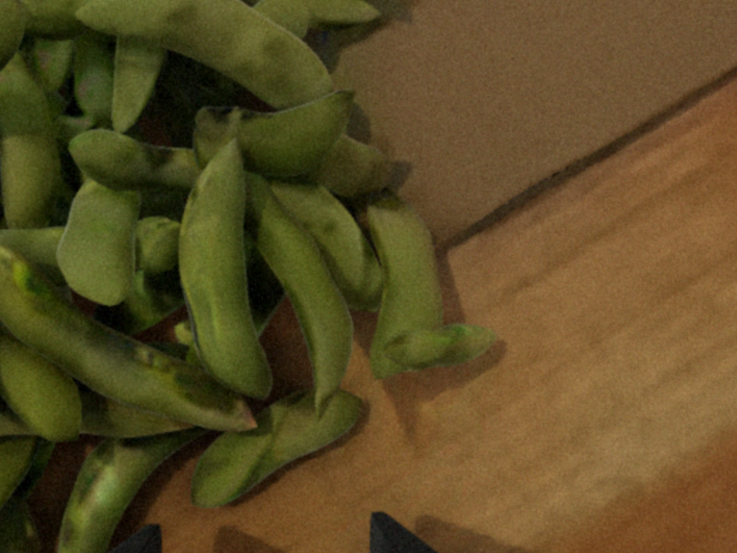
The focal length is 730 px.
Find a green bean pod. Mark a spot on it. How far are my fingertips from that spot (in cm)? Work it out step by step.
Where the fingertips would meet: pixel (265, 545), depth ≈ 15.2 cm
Green bean pod: pixel (245, 466), depth ≈ 16.5 cm
Ahead = object depth − fingertip depth = 16.5 − 15.2 = 1.3 cm
Right of the fingertips ≈ -0.5 cm
Down from the fingertips ≈ -1.2 cm
Straight-line distance = √(ahead² + right² + down²) = √(1.3² + (-0.5)² + (-1.2)²) = 1.8 cm
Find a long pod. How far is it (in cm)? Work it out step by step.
Position in the image: (121, 367)
Edges: (88, 388), (123, 333)
Apparent span = √((123 − 88)² + (388 − 333)²) = 65 px
True span ≈ 1.3 cm
Depth = focal length × true span / apparent span = 730 × 1.3 / 65 = 14.6 cm
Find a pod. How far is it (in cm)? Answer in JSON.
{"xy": [336, 328], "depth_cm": 14.2}
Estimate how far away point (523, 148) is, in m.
0.17
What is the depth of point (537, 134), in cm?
17.6
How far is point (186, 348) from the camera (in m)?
0.17
